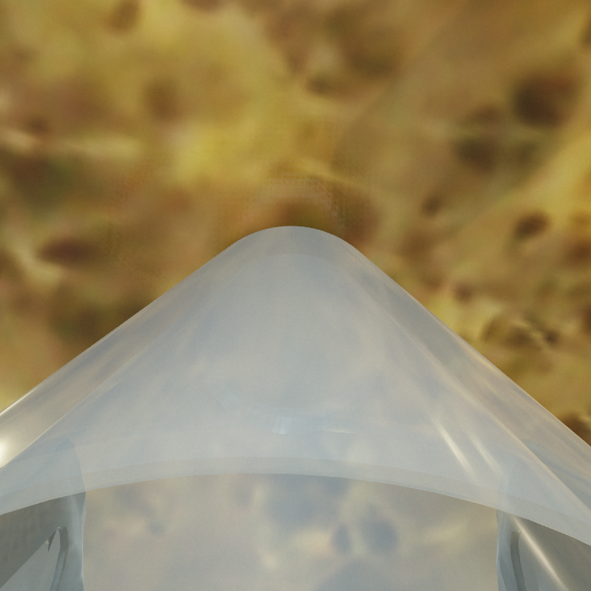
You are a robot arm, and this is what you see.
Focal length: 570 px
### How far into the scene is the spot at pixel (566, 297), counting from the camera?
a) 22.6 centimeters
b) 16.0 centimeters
a

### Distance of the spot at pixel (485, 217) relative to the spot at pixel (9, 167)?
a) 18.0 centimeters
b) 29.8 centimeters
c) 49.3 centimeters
a

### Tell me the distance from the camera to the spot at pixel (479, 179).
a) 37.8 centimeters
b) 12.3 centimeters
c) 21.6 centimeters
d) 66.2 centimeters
c

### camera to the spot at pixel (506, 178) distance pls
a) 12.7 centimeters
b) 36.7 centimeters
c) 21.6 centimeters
c

